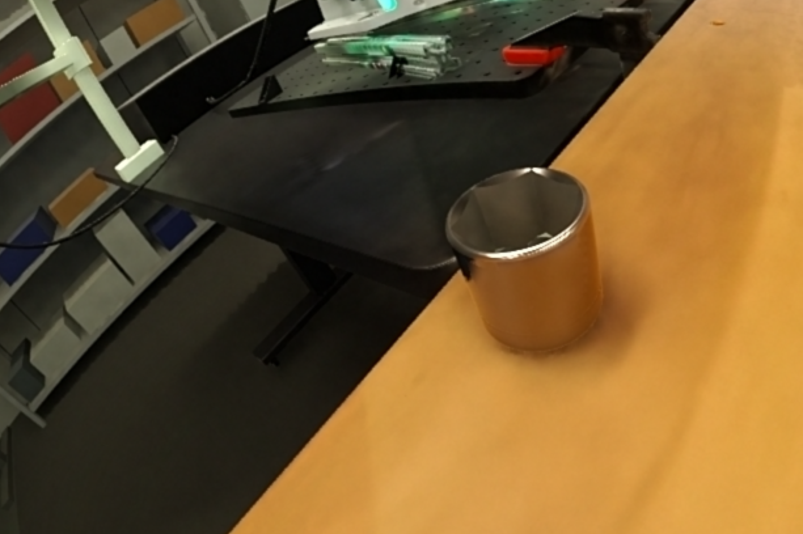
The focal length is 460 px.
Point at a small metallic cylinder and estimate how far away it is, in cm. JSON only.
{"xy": [523, 258], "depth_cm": 7.3}
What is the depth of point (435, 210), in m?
0.205
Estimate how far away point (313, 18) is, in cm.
74.1
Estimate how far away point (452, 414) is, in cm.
9.0
